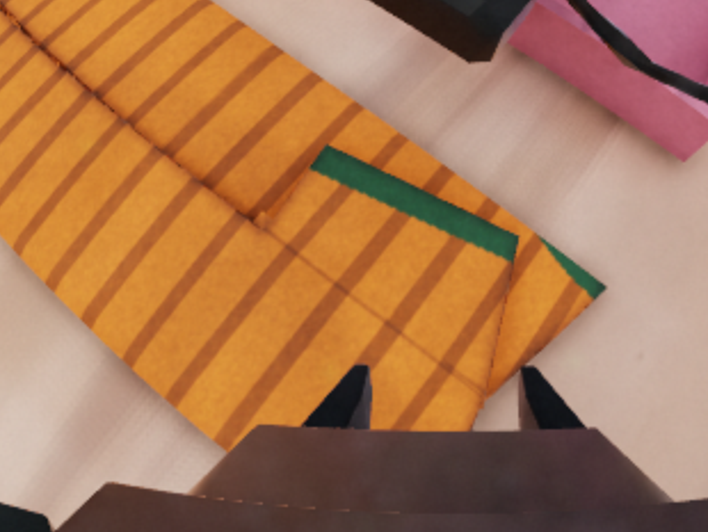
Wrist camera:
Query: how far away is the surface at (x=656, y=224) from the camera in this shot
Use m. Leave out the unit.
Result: 0.275
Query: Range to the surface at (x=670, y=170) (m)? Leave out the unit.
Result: 0.285
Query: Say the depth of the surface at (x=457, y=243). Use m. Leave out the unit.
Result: 0.252
